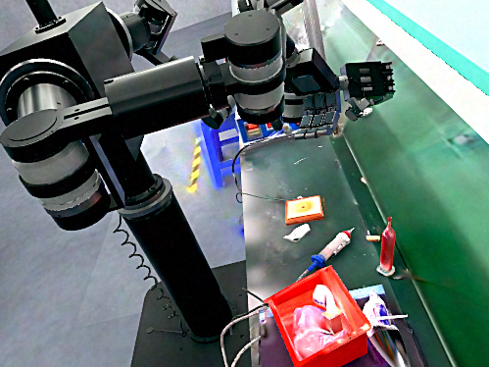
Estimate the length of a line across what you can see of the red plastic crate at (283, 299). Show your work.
Actual size ≈ 14.0 cm
Edge pixels: (284, 341), (357, 304)
Apparent size = √((357 - 284)² + (341 - 304)²) = 82 px
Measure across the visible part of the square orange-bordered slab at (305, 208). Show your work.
Actual size ≈ 10.1 cm
Edge pixels: (285, 212), (321, 205)
Apparent size = √((321 - 285)² + (212 - 205)²) = 37 px
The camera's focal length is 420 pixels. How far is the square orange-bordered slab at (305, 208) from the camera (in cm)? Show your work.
Distance from the camera = focal length · actual size / apparent size = 420 · 10.1 / 37 = 114.6 cm
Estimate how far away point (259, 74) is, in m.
0.560
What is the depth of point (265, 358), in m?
0.796
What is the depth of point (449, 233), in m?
0.991
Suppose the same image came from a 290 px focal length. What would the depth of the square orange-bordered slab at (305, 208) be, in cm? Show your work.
Distance from the camera = focal length · actual size / apparent size = 290 · 10.1 / 37 = 79.2 cm
